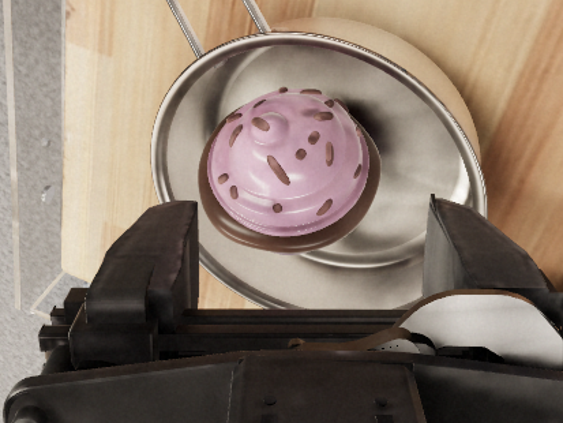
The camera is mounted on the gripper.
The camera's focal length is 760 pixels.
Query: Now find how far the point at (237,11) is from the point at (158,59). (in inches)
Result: 1.3 in
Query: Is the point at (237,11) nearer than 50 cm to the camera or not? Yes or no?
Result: Yes
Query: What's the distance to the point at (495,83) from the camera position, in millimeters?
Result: 211 mm
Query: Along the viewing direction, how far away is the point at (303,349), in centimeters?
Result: 12.5 cm
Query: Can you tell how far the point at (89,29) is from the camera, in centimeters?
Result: 24.5 cm
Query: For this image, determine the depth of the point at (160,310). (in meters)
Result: 0.136 m
